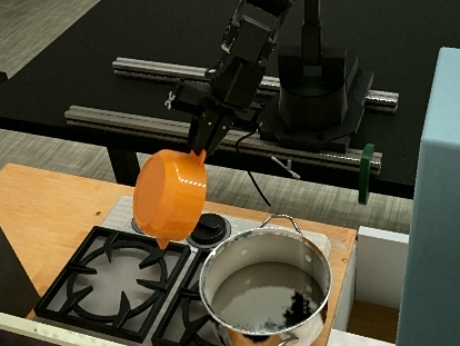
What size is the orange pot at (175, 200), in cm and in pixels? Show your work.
Actual span ≈ 9.1 cm
Edges: (169, 150), (169, 241)
Apparent span = 241 - 150 = 91 px
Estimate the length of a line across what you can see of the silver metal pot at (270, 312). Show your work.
Actual span ≈ 14.0 cm
Edges: (211, 323), (328, 260)
Apparent span = √((328 - 211)² + (323 - 260)²) = 133 px
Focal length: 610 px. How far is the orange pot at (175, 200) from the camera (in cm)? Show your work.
Distance = focal length · actual span / apparent span = 610 · 9.1 / 91 = 61.0 cm
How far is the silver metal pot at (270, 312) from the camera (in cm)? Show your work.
Distance = focal length · actual span / apparent span = 610 · 14.0 / 133 = 64.2 cm
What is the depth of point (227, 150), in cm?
98.7
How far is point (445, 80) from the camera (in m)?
0.306
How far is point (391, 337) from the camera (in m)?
0.849
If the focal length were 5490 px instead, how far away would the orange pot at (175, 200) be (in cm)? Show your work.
Distance = focal length · actual span / apparent span = 5490 · 9.1 / 91 = 549.0 cm
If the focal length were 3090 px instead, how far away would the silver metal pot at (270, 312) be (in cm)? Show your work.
Distance = focal length · actual span / apparent span = 3090 · 14.0 / 133 = 325.3 cm
